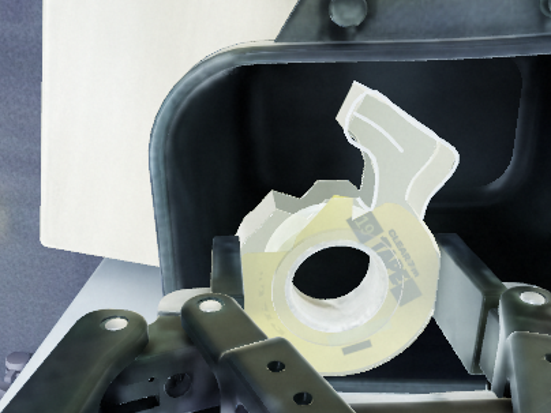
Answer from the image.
* **the small yellow tape roll located at [422, 162] depth value:** 0.152 meters
* **measured depth of pixel [420, 371]:** 0.231 meters
* **true distance the small yellow tape roll located at [422, 162] to pixel [420, 371]:** 0.109 meters
* **camera-nearest of pixel [261, 158] and pixel [2, 210]:** pixel [261, 158]
* **pixel [26, 352] depth from viewpoint:** 1.437 meters
* **camera distance difference pixel [239, 111] vs pixel [426, 45]:** 0.162 meters
* **lens-to-pixel [298, 105] distance:** 0.354 meters
* **straight-line distance pixel [239, 111] to pixel [26, 352]:** 1.299 meters
